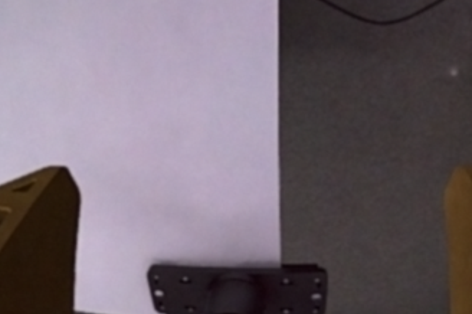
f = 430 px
1. Does point <120, 39> lie closer than 60cm to the tips of the claw?
A: Yes B: No
A
2. Robot, how far forward along the approach axis is point <163, 272> from your fingertips?
A: 20.5cm B: 12.6cm C: 33.4cm
B
3. How far should I advance the hand so its fingertips are level with point <81, 55>?
A: 39.2cm B: 25.0cm
B
4. You're trying to reach point <163, 272>. Move left or right?
A: left B: right
A
